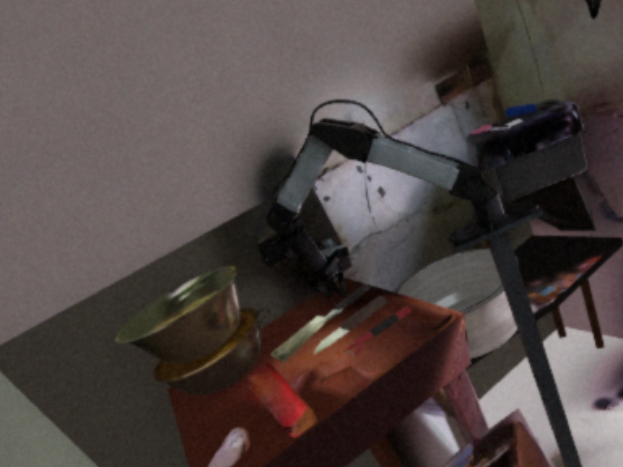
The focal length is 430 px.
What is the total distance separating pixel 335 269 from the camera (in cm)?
108.6

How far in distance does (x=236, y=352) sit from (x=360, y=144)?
0.547m

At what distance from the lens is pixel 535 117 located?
117.0cm

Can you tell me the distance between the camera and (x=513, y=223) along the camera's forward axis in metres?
0.907

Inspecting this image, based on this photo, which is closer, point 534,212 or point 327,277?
point 534,212

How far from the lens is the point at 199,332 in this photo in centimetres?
96.4

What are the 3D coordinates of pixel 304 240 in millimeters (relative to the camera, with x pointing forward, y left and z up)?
(1061, 13, -18)

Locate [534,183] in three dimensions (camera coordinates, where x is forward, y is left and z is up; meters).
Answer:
(1.200, -0.650, 0.152)

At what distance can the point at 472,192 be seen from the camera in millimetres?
893

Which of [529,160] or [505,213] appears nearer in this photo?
[505,213]

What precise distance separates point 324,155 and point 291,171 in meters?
0.089

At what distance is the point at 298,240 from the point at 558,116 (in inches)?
30.83

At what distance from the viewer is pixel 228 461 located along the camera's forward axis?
0.762 m

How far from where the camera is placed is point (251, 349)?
41.42 inches

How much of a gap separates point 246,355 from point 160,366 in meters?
0.242

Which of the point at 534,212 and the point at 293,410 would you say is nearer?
the point at 293,410

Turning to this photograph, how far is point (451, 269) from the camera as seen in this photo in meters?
1.497
